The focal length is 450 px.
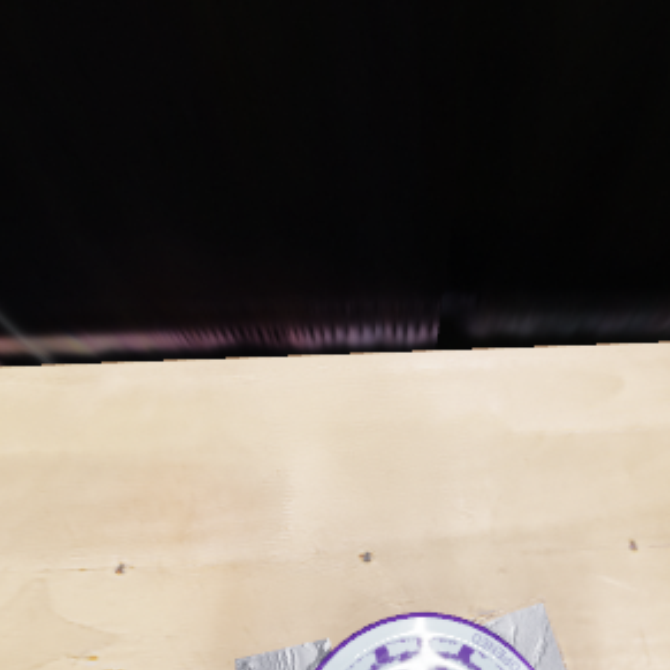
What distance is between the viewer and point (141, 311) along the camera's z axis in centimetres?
69.3

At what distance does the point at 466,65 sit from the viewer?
50.5cm

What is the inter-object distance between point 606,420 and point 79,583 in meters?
0.330

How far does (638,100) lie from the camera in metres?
0.471

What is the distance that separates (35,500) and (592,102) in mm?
559

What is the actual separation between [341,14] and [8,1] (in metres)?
0.241

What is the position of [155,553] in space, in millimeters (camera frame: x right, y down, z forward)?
(-100, 131, 249)

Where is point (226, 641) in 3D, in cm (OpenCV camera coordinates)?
(-5.7, 16.3, 20.8)

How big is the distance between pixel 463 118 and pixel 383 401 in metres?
0.353

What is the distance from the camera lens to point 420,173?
0.487 m

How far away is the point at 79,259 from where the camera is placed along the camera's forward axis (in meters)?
0.652

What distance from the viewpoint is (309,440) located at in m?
0.288

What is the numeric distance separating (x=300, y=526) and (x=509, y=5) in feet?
1.491

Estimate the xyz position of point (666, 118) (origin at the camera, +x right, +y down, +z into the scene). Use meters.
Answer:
(0.325, -0.186, 0.473)

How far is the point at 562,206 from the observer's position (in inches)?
21.60

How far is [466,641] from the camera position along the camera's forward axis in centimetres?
8.6

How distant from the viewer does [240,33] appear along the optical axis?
43.5cm
